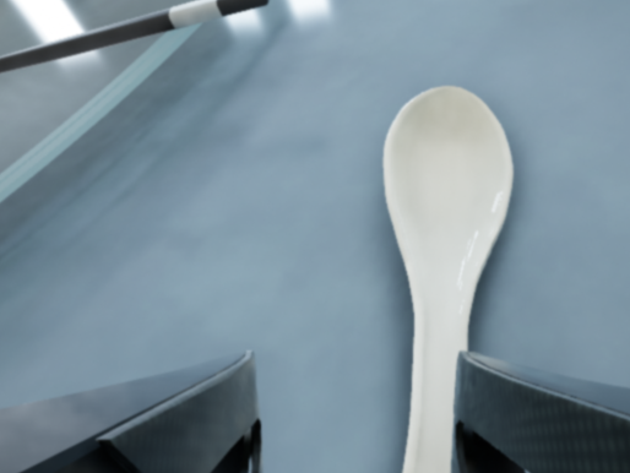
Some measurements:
Operator: the depth at the surface at (94,39)?
Robot: 0.261 m.
Operator: So how far away from us is the surface at (204,468) in this picture?
Robot: 0.057 m.
Operator: What's the depth to the surface at (510,446)?
Robot: 0.065 m.
Operator: the surface at (79,455) or the surface at (409,175) nearer to camera
Robot: The surface at (79,455).
Operator: How far does the surface at (443,221) lie from the point of view of this shot?
Robot: 0.193 m.
Operator: Let me know the depth of the surface at (400,136).
Robot: 0.197 m.
Operator: Please estimate how far the surface at (510,446) lies from the surface at (409,175).
Robot: 0.139 m.
Operator: Estimate the real-world distance between the surface at (400,136) and the surface at (79,455).
Robot: 0.174 m.
